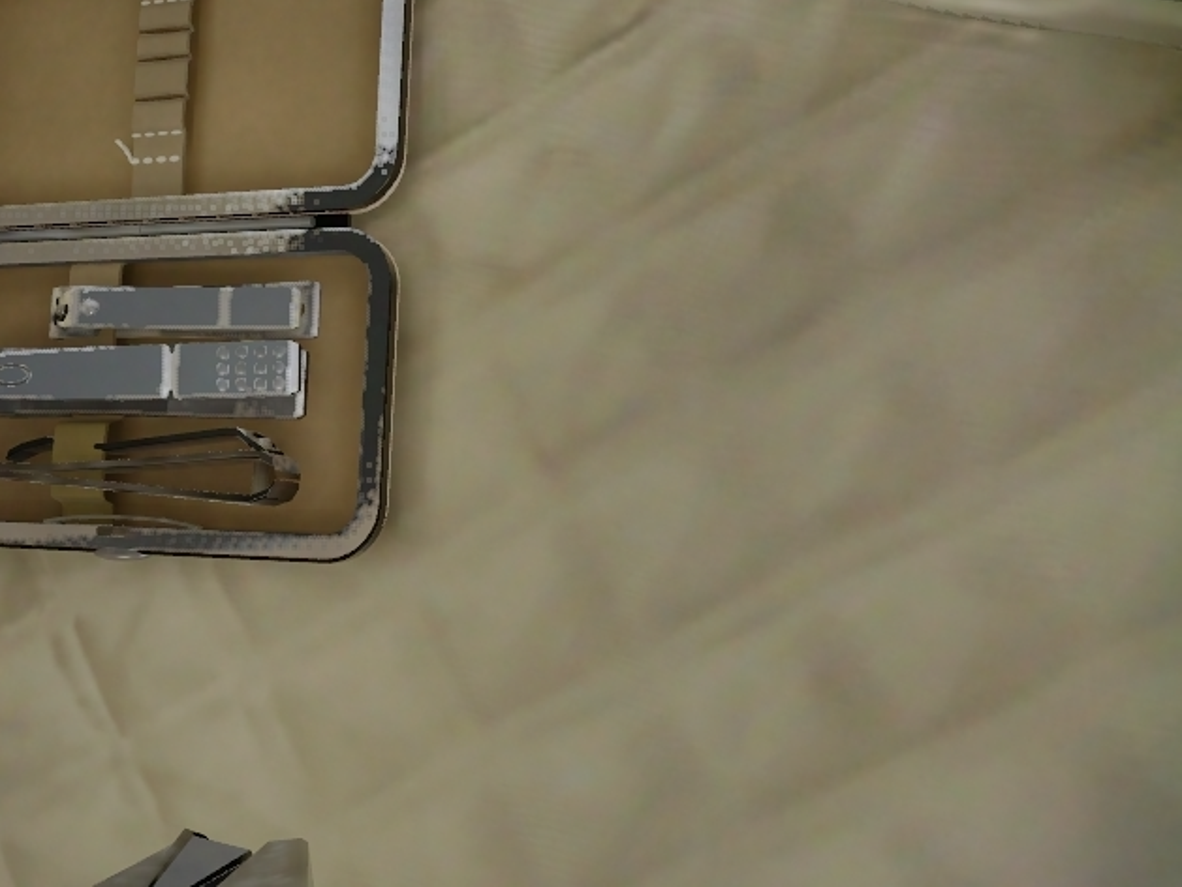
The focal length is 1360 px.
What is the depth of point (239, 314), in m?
0.252
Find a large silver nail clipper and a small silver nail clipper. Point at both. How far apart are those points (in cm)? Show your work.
Large silver nail clipper: at (40, 376), depth ~ 25.8 cm
Small silver nail clipper: at (237, 314), depth ~ 25.2 cm
Gap across the image ~ 4.0 cm
Depth gap = 25.8 - 25.2 = 0.6 cm
Straight-line distance = sqrt(gap across the image**2 + depth gap**2) = sqrt(4.0**2 + 0.6**2) = 4.0 cm
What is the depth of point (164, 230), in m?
0.260
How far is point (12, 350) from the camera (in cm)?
26.5
